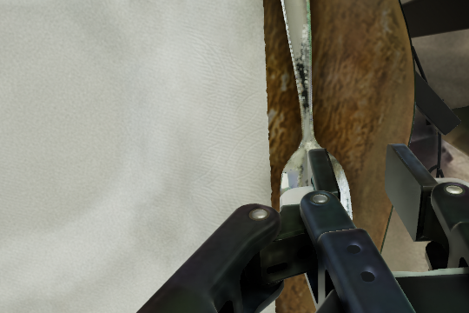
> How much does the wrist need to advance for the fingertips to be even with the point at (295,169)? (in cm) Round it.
6
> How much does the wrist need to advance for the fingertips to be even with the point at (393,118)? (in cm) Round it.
7
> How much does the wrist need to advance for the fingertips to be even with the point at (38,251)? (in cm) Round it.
5
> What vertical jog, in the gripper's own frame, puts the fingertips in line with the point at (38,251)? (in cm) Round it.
7 down
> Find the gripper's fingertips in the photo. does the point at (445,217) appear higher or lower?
lower
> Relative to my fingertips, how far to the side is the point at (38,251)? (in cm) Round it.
17 left
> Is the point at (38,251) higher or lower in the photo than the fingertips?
lower
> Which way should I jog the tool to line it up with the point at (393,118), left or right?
right
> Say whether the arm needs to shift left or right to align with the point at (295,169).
left
